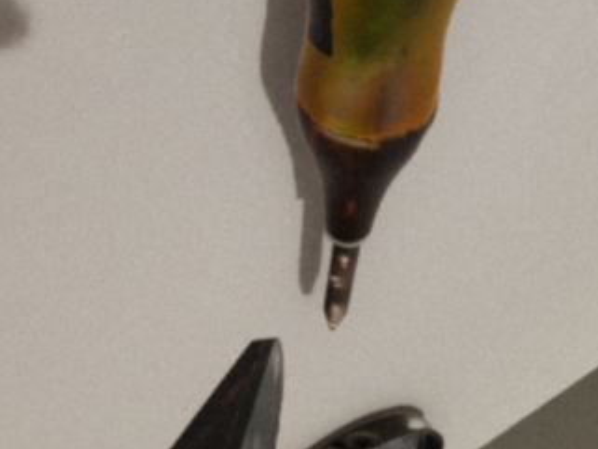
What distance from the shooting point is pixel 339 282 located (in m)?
0.166

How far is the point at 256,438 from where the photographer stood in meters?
0.075

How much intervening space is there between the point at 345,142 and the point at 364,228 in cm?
3.0

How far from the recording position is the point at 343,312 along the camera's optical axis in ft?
0.573

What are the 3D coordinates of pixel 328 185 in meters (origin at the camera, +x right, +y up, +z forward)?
(0.005, 0.007, 0.141)

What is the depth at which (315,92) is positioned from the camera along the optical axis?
0.123 metres

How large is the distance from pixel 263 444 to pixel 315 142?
62mm

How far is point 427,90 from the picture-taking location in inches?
4.82

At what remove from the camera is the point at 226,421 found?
2.84 inches

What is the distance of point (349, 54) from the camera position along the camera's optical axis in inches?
4.53

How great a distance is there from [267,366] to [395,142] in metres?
0.056

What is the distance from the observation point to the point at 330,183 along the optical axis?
140 millimetres

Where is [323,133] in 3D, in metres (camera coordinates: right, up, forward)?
(0.004, 0.014, 0.127)

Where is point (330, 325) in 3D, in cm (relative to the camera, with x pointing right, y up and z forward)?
(0.7, -2.2, 18.0)

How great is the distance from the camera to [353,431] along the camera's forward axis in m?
0.246
